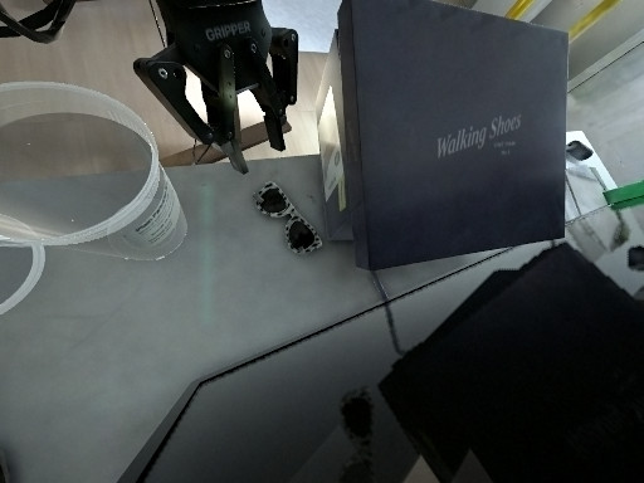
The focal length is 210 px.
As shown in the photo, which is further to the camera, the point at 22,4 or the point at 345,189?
the point at 22,4

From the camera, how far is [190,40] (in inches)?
5.61

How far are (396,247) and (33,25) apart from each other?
356 millimetres

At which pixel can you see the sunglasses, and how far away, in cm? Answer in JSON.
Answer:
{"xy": [302, 237], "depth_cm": 29.5}

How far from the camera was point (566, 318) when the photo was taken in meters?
0.107

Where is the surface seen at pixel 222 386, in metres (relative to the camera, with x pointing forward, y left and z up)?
(0.168, 0.081, -0.117)

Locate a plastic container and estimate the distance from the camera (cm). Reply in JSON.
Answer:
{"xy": [86, 171], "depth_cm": 19.7}

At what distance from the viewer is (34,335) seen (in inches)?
7.95

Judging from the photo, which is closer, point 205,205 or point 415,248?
point 415,248

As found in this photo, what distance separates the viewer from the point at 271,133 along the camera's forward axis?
0.245 m

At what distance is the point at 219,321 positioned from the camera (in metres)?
0.250

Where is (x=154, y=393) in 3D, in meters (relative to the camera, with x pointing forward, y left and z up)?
(0.216, 0.175, -0.158)

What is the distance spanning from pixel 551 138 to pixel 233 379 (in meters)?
0.464

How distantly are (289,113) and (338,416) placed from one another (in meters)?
1.314

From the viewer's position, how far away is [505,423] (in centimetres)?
6.4

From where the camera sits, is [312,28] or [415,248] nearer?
[415,248]

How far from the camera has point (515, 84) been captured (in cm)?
25.0

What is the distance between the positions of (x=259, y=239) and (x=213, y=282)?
0.079 metres

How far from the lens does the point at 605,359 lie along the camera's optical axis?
0.247 ft
